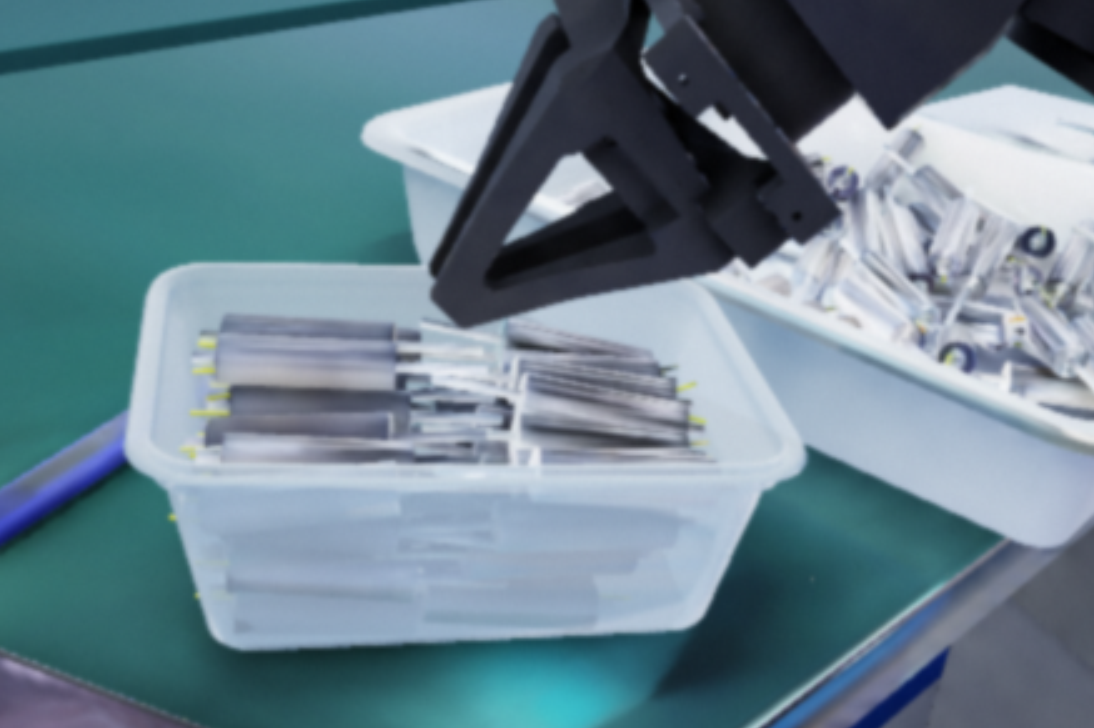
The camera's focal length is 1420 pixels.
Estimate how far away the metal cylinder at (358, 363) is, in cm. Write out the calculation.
Real size ≈ 8.3 cm
Endpoints: (193, 357), (487, 368)
Size in the image = √((487 - 193)² + (368 - 357)²) = 294 px
Depth = focal length × real size / size in the image = 1420 × 8.3 / 294 = 40.1 cm
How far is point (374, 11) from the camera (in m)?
1.040
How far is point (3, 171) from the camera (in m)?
0.683
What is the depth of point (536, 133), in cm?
35.1
